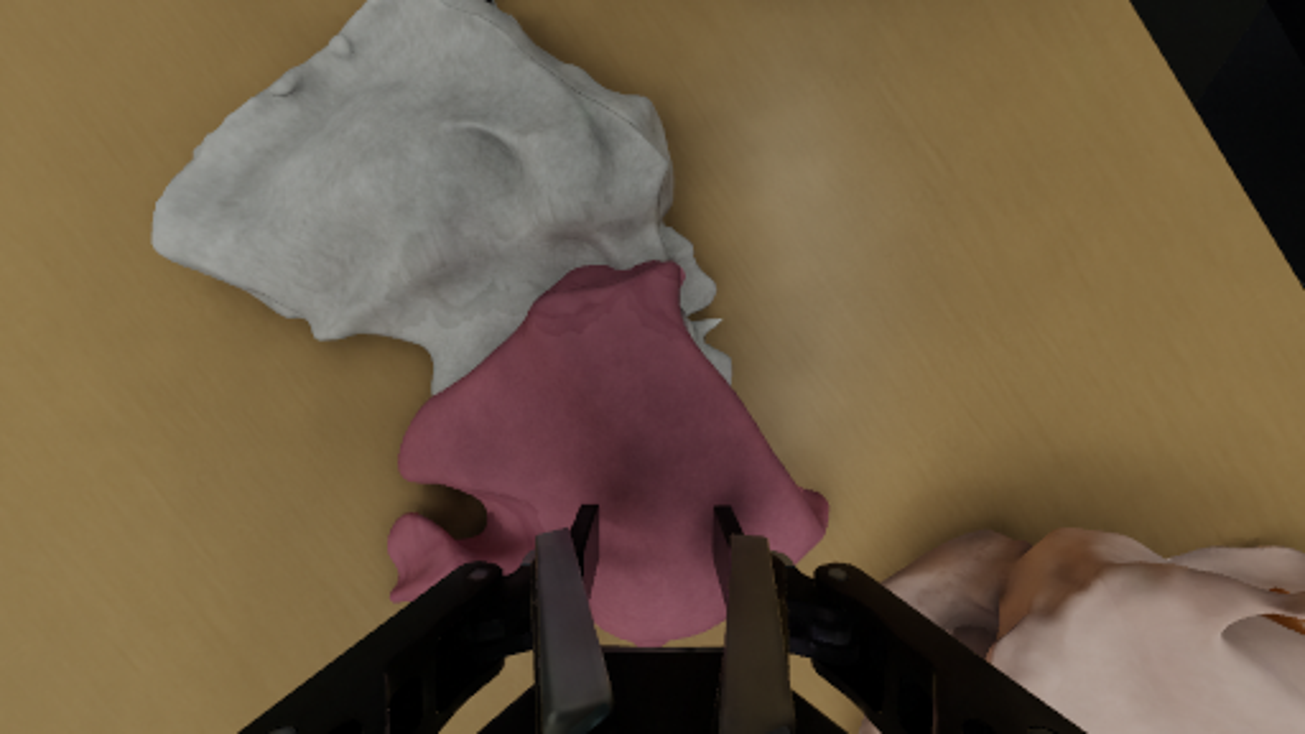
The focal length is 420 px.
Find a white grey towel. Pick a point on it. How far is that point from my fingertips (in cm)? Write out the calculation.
Where the fingertips would meet: at (656, 528), depth ≈ 16.4 cm
White grey towel: at (299, 189), depth ≈ 17.5 cm
Forward = object depth - fingertip depth = 17.5 - 16.4 = 1.1 cm
Right of the fingertips ≈ -14.9 cm
Down from the fingertips ≈ -13.6 cm
Distance = sqrt(forward^2 + right^2 + down^2) = sqrt(1.1^2 + (-14.9)^2 + (-13.6)^2) = 20.2 cm
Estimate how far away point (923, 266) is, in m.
0.219
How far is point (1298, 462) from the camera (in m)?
0.229
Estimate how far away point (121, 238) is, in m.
0.215
